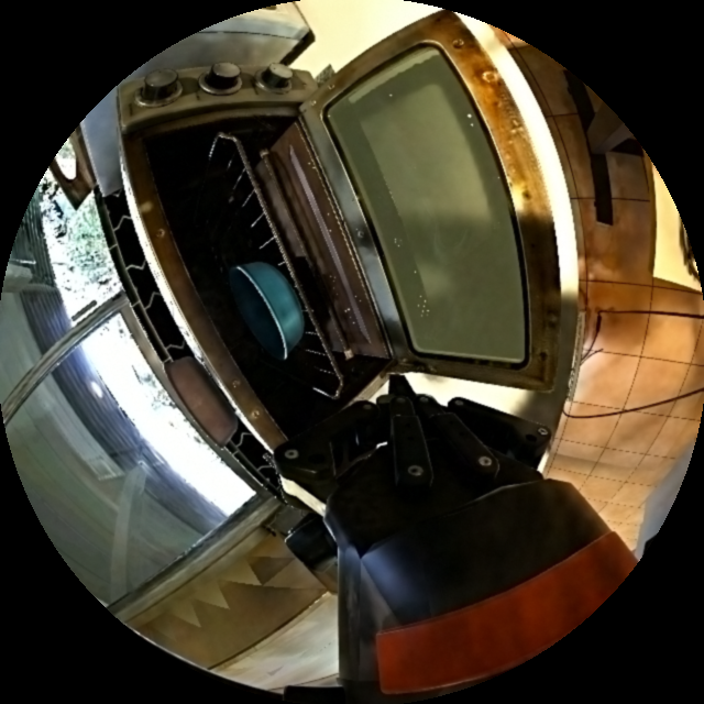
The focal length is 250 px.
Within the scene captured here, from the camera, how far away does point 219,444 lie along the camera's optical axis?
0.207 metres

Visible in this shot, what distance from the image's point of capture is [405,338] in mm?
276

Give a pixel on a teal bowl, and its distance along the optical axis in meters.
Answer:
[264, 286], 0.200 meters

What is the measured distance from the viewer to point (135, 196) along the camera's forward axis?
0.101m

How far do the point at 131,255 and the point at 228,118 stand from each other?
452 millimetres

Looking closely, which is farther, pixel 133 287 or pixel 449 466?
pixel 133 287

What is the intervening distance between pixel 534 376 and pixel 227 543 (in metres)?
0.948

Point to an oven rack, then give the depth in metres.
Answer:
(341, 382), 0.267 metres

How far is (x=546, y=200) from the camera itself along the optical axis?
105 millimetres

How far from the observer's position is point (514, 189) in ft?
0.381

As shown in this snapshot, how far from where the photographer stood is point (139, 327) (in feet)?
1.460

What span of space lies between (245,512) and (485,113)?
1023 millimetres

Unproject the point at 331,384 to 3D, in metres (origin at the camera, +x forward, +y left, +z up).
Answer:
(0.312, 0.026, -0.042)

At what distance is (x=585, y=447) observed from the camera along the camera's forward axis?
1003 mm

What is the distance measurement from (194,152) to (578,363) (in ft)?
2.023

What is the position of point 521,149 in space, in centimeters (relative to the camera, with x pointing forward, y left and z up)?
(9.3, -11.2, 13.4)

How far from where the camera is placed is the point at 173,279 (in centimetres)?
13.6

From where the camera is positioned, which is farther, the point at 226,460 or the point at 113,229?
the point at 226,460

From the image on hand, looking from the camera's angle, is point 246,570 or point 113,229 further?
point 246,570
